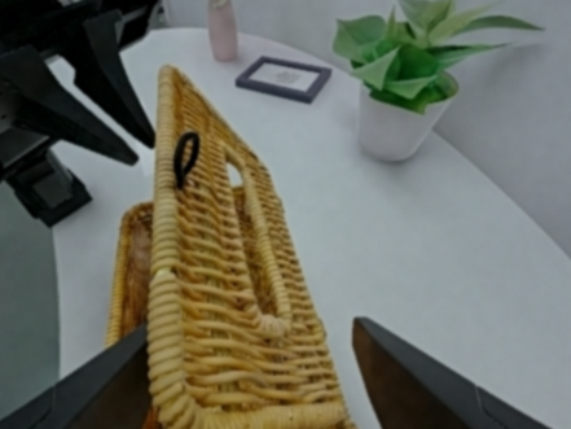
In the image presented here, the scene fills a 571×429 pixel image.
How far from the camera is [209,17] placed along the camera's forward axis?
1.725 ft

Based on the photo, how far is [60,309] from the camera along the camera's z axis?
27.2cm

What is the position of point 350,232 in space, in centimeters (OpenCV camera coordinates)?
(6.9, 1.7, 34.6)

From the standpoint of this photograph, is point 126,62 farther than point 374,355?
Yes

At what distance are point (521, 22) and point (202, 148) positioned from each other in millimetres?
355

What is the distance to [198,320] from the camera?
88mm

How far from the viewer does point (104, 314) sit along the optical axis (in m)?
0.27

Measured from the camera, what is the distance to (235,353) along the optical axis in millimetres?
258

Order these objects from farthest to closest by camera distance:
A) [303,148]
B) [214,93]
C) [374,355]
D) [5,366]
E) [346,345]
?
[5,366] > [214,93] > [303,148] > [346,345] > [374,355]

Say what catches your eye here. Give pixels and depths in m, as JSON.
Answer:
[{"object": "tan wicker box", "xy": [170, 245], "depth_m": 0.085}, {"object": "green plant", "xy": [395, 101], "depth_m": 0.312}, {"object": "pink vase", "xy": [222, 13], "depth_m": 0.516}]

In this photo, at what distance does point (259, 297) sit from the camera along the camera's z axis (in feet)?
0.94

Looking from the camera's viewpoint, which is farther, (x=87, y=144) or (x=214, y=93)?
(x=214, y=93)

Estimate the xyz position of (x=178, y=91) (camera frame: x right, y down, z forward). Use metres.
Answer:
(-0.062, -0.070, 0.150)

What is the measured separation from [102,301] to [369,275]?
0.884ft

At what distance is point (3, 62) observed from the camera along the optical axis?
0.349ft

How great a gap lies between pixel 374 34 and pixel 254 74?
267 mm

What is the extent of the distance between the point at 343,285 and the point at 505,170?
0.28 metres

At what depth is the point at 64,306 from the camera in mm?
274
